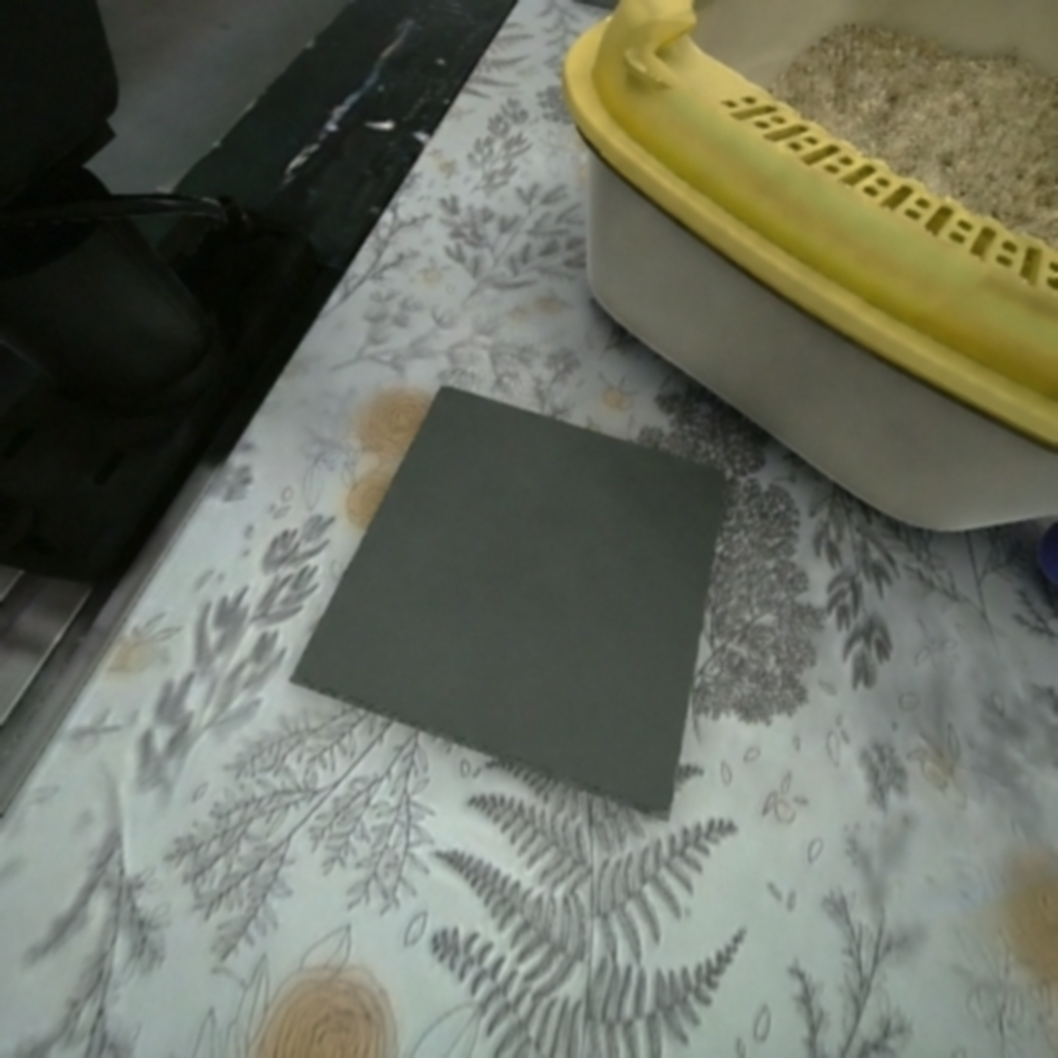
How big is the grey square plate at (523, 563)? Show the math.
Actual size ≈ 12.6 cm
Edge pixels: (367, 525), (698, 647)
Apparent size = √((698 - 367)² + (647 - 525)²) = 353 px
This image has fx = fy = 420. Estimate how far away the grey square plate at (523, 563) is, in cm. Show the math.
Distance = focal length · actual size / apparent size = 420 · 12.6 / 353 = 15.0 cm
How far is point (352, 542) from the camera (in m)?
0.177
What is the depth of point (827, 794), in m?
0.152
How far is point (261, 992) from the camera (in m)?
0.125
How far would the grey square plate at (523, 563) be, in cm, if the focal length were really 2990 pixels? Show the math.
Distance = focal length · actual size / apparent size = 2990 · 12.6 / 353 = 106.7 cm
